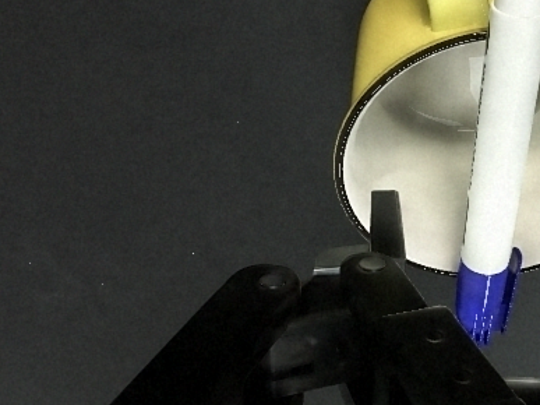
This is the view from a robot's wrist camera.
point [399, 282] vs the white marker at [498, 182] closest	point [399, 282]
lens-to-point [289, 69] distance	27.6 cm
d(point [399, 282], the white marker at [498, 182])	7.3 cm
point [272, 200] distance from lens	32.8 cm
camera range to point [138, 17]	26.9 cm
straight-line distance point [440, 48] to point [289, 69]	11.7 cm
